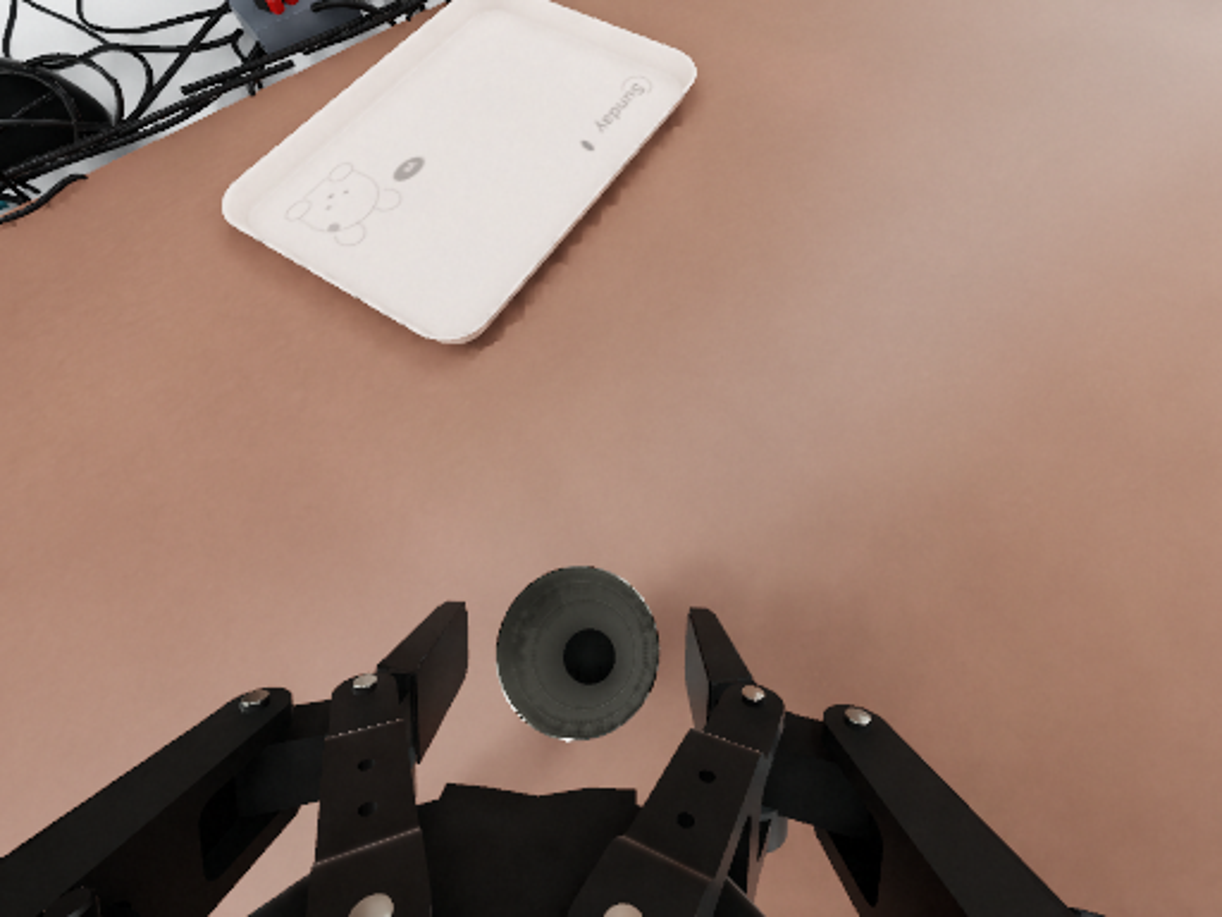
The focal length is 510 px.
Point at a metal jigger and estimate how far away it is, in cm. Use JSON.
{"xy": [574, 672], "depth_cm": 19.1}
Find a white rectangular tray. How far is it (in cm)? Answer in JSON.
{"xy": [538, 103], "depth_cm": 39.8}
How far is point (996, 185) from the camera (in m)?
0.364
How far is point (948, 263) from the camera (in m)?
0.340
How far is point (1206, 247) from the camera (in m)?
0.341
